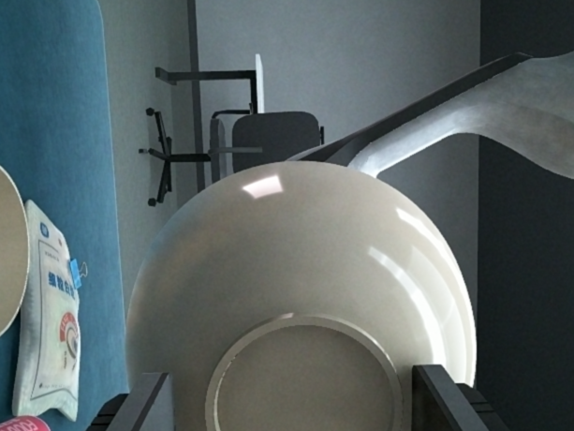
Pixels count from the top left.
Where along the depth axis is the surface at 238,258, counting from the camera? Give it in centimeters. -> That's 14.9 centimeters.
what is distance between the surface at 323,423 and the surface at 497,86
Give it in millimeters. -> About 359 millimeters, straight-line.
